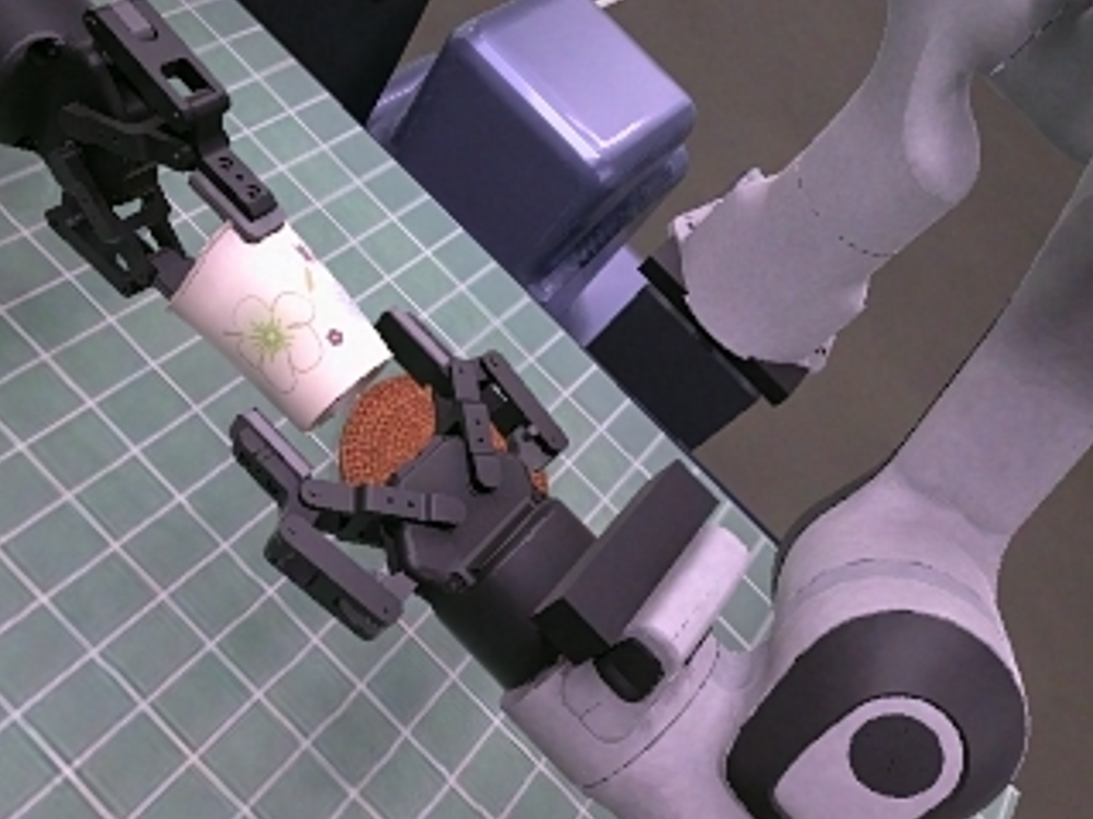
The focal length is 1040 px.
the white paper cup at x=289, y=347 width, estimated	56 mm
